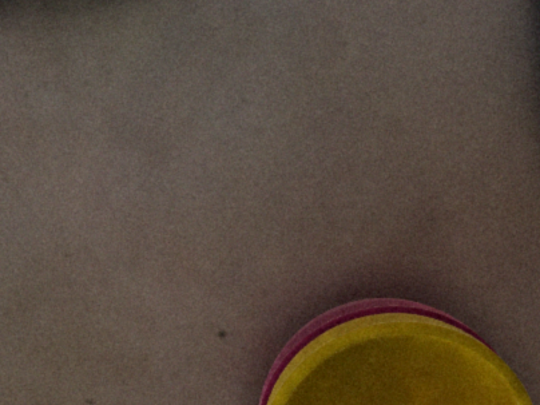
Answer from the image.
the point at (x=166, y=70) camera range	0.238 metres
sensor-to-point at (x=8, y=276) distance	0.244 metres
the point at (x=87, y=104) depth from viewpoint	0.238 metres
the point at (x=100, y=174) depth	0.241 metres
the point at (x=480, y=182) depth from viewpoint	0.247 metres
depth of the point at (x=15, y=104)	0.237 metres
measured depth of the point at (x=411, y=183)	0.246 metres
